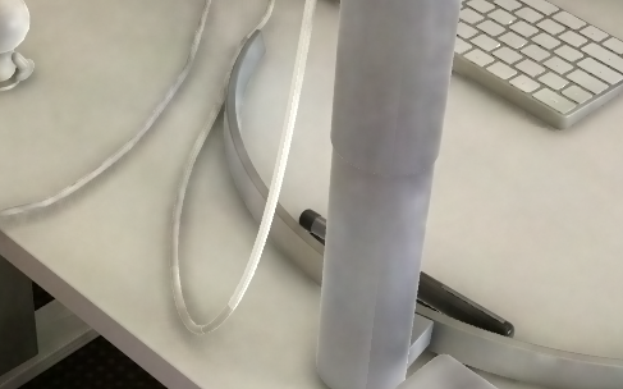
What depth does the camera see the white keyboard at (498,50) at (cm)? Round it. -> I'd estimate 93 cm.
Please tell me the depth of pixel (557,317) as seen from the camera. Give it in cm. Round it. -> Roughly 75 cm from the viewpoint.
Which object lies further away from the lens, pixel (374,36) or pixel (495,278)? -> Probably pixel (495,278).
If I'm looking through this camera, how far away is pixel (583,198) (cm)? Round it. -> Around 84 cm.
